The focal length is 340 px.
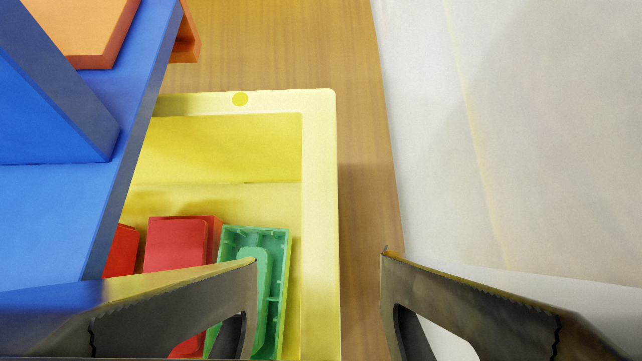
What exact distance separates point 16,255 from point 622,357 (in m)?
0.086

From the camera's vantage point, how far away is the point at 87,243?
0.064 m

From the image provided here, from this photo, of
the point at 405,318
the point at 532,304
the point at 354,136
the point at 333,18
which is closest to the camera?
the point at 532,304

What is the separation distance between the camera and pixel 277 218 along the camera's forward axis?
0.182 meters

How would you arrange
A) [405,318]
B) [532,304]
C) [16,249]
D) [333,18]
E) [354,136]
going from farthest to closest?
[333,18] → [354,136] → [405,318] → [16,249] → [532,304]

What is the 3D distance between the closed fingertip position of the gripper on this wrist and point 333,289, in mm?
6

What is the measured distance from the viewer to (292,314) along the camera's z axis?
0.169 meters

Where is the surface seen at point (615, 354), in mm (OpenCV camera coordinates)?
(20, 12, 24)

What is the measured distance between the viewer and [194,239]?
15.6 cm

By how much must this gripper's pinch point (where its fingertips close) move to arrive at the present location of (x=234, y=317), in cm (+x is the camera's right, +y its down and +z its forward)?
(-2.1, 0.7, -1.4)

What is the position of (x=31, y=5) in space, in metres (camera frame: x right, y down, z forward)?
(-0.080, -0.049, 0.094)

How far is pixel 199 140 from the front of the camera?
5.24 inches

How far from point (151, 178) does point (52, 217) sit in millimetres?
117

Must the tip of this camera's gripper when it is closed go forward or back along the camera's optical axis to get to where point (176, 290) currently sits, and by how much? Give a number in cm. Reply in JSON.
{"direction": "back", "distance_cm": 5.5}

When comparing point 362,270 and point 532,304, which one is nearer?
point 532,304

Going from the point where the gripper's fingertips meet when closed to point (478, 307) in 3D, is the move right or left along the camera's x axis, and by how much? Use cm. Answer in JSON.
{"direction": "right", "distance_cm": 1.9}

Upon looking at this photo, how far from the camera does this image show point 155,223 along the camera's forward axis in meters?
0.158

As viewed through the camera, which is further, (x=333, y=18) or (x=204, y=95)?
(x=333, y=18)

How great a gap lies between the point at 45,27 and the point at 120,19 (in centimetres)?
1.9

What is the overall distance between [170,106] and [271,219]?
0.275ft

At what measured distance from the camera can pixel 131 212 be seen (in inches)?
7.22

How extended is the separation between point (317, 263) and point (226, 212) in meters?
0.096

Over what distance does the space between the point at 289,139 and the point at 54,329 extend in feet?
0.371

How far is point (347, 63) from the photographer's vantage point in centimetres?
21.3

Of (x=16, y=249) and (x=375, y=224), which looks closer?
(x=16, y=249)

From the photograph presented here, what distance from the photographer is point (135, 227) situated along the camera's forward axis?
0.594 ft

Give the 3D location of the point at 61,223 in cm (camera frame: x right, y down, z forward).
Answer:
(-5.0, 0.8, 6.6)
